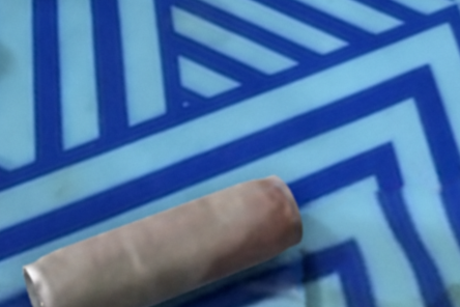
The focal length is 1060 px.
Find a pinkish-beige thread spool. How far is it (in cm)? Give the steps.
Location: (75, 281)
Opposite edges: (32, 305), (297, 206)
Size in pixels = √((297 − 32)² + (305 − 206)²) = 283 px
Real size ≈ 6.3 cm
Depth = focal length × real size / size in pixels = 1060 × 6.3 / 283 = 23.6 cm
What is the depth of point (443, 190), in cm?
26.4
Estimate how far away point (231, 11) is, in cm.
29.7
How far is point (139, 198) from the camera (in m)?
0.256
